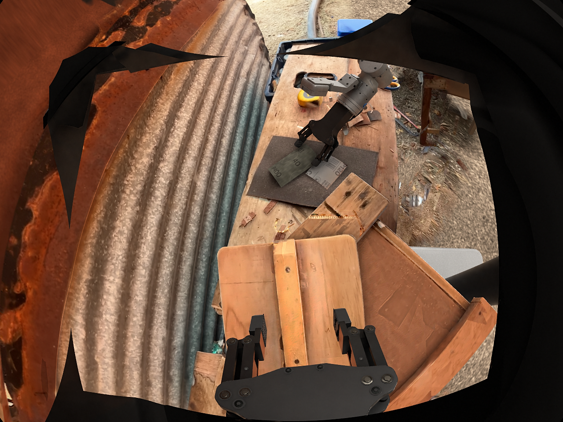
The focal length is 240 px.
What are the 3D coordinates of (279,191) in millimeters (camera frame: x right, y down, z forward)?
(-6, -45, 552)

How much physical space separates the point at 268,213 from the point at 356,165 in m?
0.234

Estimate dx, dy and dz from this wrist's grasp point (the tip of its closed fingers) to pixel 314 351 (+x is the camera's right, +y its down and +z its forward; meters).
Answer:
(0.020, 0.065, 0.053)

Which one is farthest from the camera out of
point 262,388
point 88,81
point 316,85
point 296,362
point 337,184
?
point 337,184

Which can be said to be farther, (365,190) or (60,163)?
(365,190)

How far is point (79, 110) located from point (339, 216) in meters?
0.258

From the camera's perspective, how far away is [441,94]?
1.159 meters

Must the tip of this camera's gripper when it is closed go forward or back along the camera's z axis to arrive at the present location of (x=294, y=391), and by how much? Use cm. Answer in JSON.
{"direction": "back", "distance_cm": 7.1}

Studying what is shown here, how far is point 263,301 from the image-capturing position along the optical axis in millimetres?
232

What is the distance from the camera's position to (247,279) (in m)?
0.239

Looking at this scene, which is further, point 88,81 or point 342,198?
point 342,198

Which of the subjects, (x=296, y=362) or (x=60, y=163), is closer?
(x=60, y=163)

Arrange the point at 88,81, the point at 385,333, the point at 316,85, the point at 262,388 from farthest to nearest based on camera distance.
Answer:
the point at 316,85
the point at 385,333
the point at 262,388
the point at 88,81

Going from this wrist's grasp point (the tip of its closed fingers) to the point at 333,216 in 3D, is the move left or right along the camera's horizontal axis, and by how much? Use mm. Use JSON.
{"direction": "right", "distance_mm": 43}

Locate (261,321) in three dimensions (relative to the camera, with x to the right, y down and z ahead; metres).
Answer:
(-0.014, 0.075, 0.152)

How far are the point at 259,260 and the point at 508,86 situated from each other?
242 mm

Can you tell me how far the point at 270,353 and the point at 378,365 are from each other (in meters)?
0.147

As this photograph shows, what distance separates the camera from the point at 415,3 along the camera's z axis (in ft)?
0.031

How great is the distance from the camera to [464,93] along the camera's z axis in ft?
2.905

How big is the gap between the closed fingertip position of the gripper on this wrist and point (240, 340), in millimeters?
47

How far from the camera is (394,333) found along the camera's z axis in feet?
0.711

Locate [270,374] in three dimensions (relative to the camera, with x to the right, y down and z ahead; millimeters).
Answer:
(-6, 84, 104)

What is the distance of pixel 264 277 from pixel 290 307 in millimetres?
47

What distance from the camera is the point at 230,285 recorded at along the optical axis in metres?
0.239

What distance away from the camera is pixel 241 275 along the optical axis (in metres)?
0.240

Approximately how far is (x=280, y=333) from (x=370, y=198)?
0.174 m

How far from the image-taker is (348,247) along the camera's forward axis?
237 millimetres
